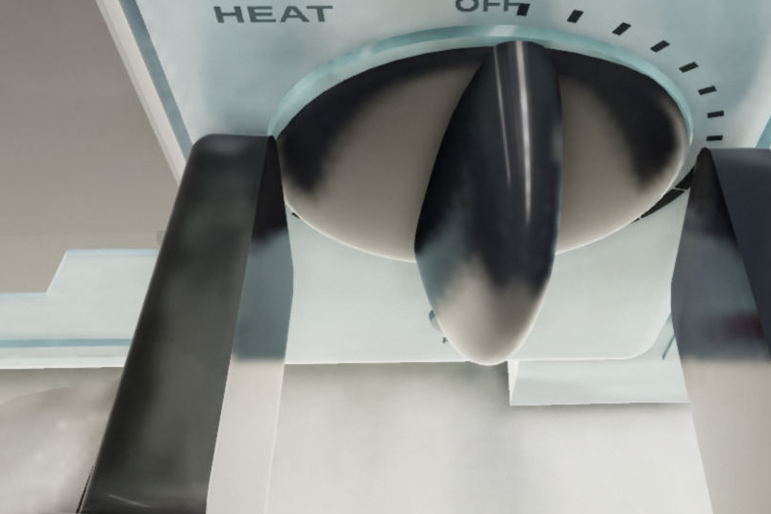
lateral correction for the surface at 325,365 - 0.9in to the left.
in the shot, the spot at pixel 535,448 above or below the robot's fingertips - Below.
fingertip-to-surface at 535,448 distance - 3.4in.
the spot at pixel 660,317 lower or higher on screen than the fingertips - Lower.
